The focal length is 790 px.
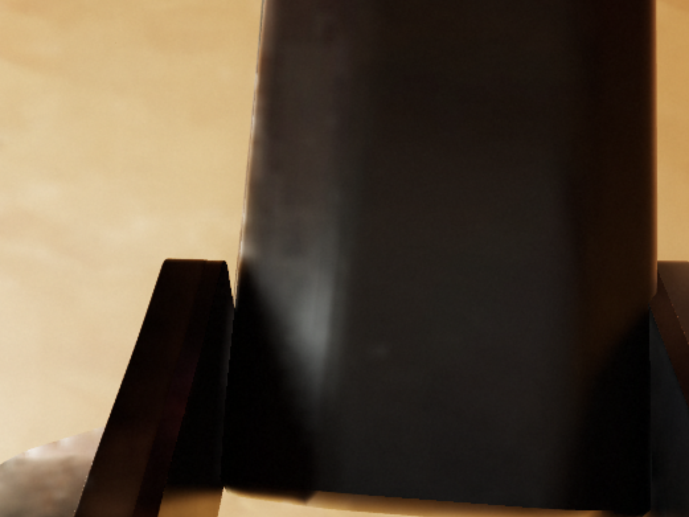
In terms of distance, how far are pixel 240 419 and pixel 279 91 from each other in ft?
0.128

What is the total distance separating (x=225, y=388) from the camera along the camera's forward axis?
0.096 metres

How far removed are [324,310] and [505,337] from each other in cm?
2.0

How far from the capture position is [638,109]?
88 mm

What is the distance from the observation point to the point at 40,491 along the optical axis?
75mm

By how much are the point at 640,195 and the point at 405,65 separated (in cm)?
3.0

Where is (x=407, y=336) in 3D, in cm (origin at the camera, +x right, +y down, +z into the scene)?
(0.7, 0.8, 8.4)

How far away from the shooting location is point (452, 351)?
0.274 ft

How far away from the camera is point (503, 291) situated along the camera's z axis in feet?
0.273

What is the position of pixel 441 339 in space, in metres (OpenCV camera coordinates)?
(0.010, 0.009, 0.084)

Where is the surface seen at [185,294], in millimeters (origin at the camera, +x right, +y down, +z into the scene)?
(-18, 4, 90)

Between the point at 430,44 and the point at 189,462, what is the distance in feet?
0.170

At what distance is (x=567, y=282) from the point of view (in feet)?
0.271

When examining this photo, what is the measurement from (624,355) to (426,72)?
0.038 meters

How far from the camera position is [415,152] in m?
0.087

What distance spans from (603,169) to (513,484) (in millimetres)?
35

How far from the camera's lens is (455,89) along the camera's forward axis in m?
0.087

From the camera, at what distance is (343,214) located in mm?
88
